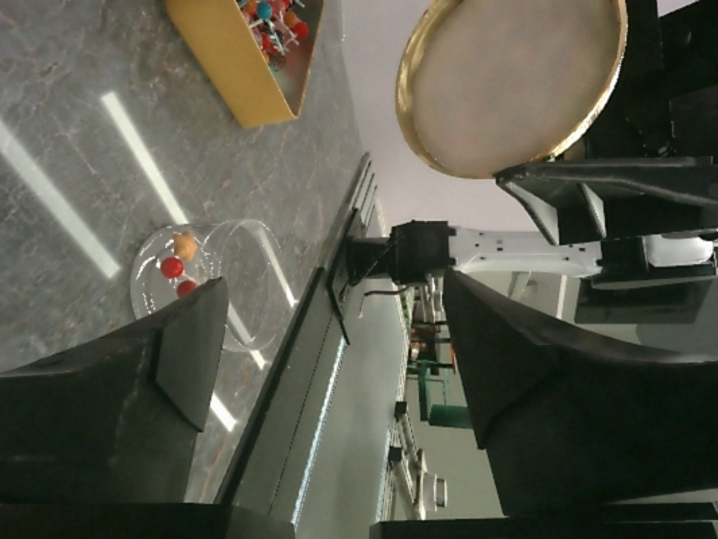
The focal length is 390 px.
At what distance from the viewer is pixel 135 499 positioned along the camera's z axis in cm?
8.5

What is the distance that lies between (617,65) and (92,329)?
0.248 meters

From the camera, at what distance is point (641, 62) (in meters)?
0.189

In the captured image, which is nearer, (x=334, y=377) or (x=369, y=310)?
(x=334, y=377)

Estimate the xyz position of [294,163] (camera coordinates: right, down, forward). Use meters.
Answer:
(-0.076, -0.121, 0.438)

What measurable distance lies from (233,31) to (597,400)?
0.290 m

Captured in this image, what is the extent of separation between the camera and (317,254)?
49.3 centimetres

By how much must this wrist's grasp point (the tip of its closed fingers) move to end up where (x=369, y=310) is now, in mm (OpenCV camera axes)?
(28, 76, 579)

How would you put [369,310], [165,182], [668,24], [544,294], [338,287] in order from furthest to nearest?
[544,294] → [369,310] → [338,287] → [165,182] → [668,24]

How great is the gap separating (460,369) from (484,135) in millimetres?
99

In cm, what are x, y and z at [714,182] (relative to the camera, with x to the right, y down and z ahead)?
(13.1, -3.2, 15.2)

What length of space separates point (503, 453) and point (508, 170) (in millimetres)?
95

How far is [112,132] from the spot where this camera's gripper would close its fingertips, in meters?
0.161

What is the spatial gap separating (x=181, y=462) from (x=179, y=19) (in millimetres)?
273

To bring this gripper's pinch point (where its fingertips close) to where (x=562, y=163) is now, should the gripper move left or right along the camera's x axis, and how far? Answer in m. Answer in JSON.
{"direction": "right", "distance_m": 0.083}

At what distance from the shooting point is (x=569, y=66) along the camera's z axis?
0.150 meters

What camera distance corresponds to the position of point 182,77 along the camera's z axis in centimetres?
26.3

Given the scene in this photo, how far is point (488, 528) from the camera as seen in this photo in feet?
0.232

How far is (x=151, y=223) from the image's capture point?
23.0 centimetres

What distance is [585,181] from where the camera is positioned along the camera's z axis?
0.147 metres

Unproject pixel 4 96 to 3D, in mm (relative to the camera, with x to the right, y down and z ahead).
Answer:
(-152, -74, 155)

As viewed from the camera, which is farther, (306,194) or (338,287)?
(338,287)

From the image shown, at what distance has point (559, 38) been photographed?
5.95 inches

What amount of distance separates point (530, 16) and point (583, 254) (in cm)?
43.1

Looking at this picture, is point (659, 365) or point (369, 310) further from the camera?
point (369, 310)

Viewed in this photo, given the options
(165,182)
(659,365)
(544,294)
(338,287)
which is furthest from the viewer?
(544,294)

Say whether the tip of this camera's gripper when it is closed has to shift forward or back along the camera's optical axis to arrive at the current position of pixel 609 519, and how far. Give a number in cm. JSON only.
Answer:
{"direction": "back", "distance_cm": 7.2}
